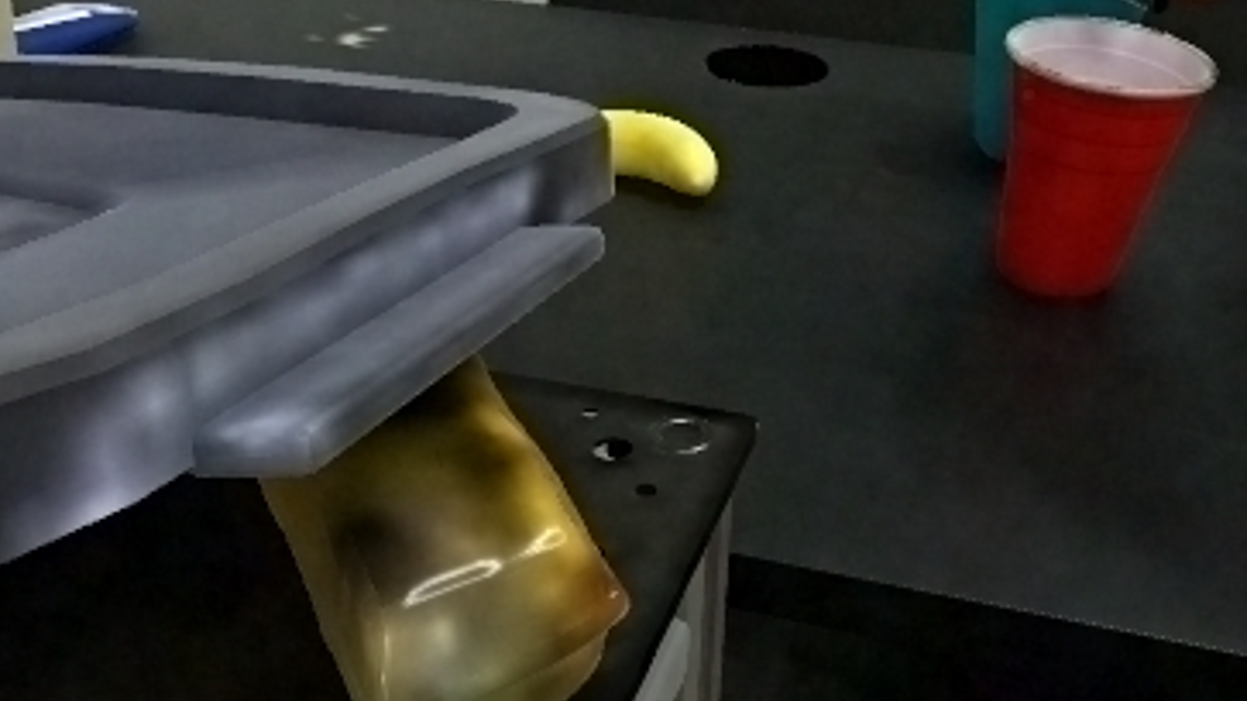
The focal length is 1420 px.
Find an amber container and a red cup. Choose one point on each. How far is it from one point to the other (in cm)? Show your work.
Amber container: pixel (479, 651), depth ≈ 23.0 cm
Red cup: pixel (1059, 225), depth ≈ 55.4 cm
Difference in the image plane ≈ 20.9 cm
Depth difference = 55.4 - 23.0 = 32.4 cm
Straight-line distance = sqrt(difference in the image plane^2 + depth difference^2) = sqrt(20.9^2 + 32.4^2) = 38.6 cm
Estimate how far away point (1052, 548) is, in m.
0.436
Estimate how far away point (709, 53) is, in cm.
82.5
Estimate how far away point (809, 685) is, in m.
1.407
